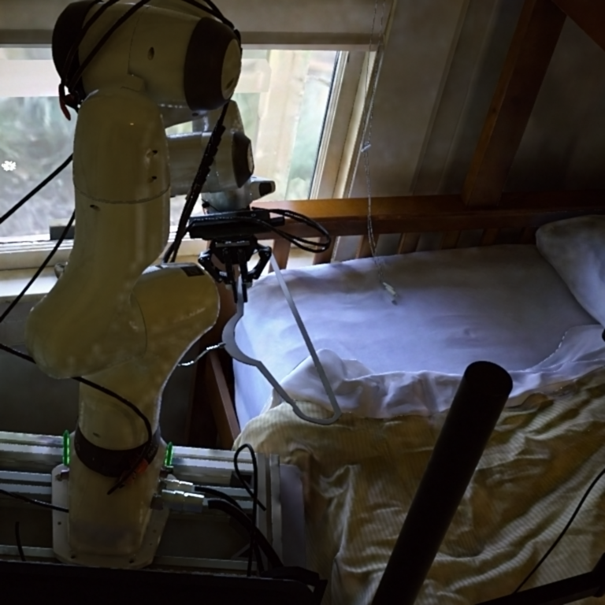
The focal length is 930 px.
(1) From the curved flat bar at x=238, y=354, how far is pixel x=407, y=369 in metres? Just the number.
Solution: 0.39
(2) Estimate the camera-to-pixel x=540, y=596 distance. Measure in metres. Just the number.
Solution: 0.96
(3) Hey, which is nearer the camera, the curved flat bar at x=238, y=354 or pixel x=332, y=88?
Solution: curved flat bar at x=238, y=354
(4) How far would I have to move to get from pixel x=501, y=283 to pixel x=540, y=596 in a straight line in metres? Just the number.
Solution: 1.14
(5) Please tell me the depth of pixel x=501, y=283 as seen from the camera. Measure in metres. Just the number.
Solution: 2.02
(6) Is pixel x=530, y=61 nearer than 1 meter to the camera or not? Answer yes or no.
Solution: No.
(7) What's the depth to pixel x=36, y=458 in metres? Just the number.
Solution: 1.43
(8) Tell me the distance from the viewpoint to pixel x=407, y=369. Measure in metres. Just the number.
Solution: 1.77
